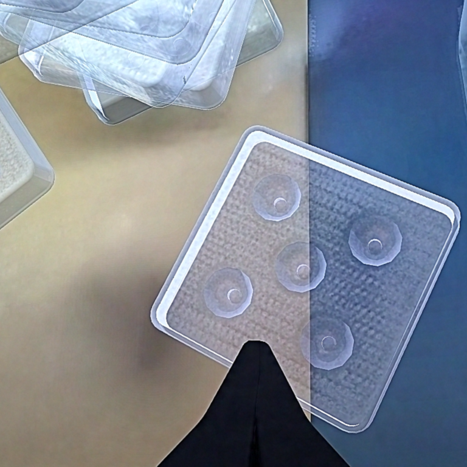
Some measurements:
pre-approach end effector alignment for the spot at pixel 51,399 = 95mm to the left / 111mm down
the spot at pixel 79,304 side-to-side offset from the jaws = 85mm to the left
distance camera to the spot at pixel 79,304 = 260mm
forward distance from the jaw tips along the approach axis to the spot at pixel 51,399 = 94mm
